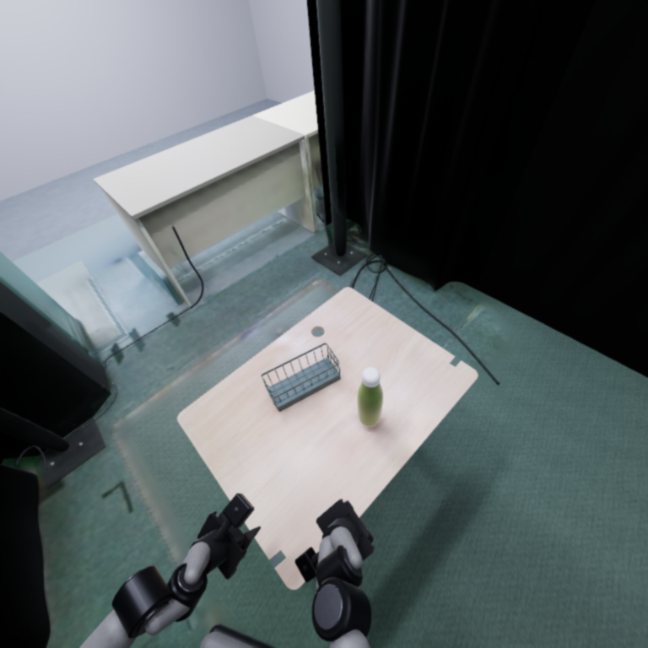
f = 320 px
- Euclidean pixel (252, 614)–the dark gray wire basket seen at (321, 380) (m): 1.00
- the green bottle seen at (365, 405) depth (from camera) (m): 0.82
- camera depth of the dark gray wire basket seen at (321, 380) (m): 1.02
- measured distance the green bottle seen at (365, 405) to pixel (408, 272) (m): 1.65
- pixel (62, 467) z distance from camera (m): 1.62
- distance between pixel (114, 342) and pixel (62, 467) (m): 0.79
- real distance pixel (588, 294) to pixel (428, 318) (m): 0.82
